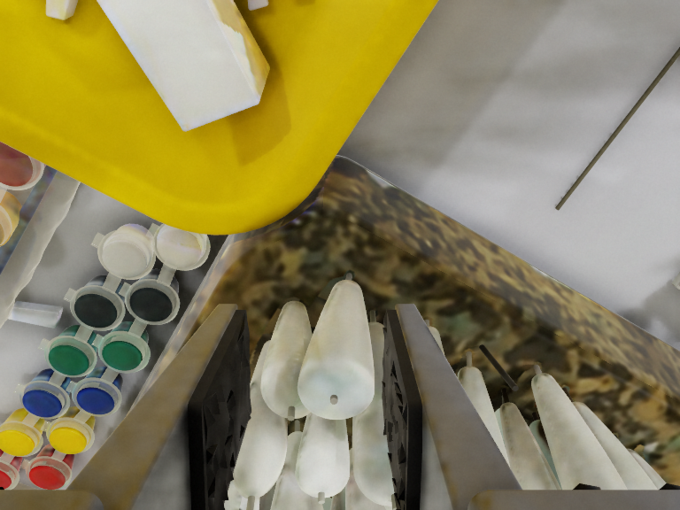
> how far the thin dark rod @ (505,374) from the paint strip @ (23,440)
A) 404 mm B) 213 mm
B)
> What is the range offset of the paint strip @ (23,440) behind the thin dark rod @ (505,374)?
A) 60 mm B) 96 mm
B)
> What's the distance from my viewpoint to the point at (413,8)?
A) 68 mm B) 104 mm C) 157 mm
C)
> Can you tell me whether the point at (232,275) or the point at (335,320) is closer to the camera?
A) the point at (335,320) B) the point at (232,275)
A)
